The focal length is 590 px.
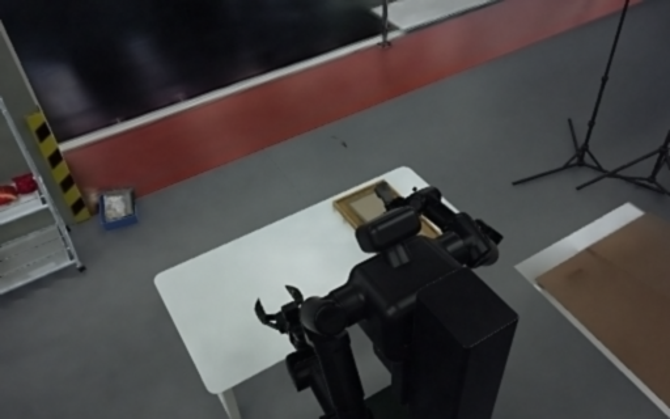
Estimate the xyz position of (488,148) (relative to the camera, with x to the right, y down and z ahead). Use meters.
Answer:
(1.045, -0.414, 4.010)

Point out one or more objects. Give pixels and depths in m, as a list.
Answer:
- wooden tray (353, 215): 2.441 m
- rack (28, 206): 3.110 m
- tripod (597, 105): 3.508 m
- blue bin (113, 224): 3.601 m
- container (130, 203): 3.679 m

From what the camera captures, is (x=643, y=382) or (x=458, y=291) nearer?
(x=458, y=291)

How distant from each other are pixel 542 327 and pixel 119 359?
2110 millimetres

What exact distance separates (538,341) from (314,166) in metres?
1.825

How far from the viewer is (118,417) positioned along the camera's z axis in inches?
106.69

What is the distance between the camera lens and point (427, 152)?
158.12 inches

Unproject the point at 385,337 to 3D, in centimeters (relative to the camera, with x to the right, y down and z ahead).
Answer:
(12.2, 30.8, 142.2)

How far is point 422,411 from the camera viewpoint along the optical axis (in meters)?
1.556

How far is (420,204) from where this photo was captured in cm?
196.1

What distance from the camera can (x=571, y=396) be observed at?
266.0cm

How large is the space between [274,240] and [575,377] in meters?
1.545

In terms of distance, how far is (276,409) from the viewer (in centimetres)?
269.4

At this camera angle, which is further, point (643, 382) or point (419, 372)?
point (643, 382)

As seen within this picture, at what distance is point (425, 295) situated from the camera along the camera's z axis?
129.9 cm

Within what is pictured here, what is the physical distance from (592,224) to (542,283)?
58.2cm

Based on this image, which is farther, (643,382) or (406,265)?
(643,382)

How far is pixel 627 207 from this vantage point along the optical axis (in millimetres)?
3518
